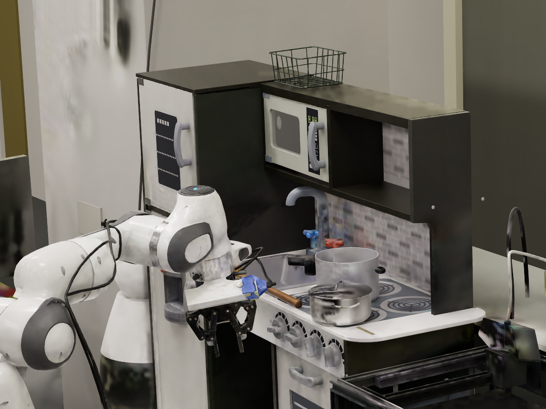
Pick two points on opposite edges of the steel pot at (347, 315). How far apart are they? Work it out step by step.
Real span ≈ 11.4 cm
Opposite edges: (309, 309), (371, 307)
Span in pixels = √((371 - 309)² + (309 - 307)²) = 62 px
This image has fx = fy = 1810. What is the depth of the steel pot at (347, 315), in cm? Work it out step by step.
Depth = focal length · real span / span in pixels = 1810 · 11.4 / 62 = 332.8 cm
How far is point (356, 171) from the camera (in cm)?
362.0
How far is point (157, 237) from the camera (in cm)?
331.5
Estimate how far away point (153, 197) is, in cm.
401.3
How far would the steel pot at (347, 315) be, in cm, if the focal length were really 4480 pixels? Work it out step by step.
Depth = focal length · real span / span in pixels = 4480 · 11.4 / 62 = 823.7 cm
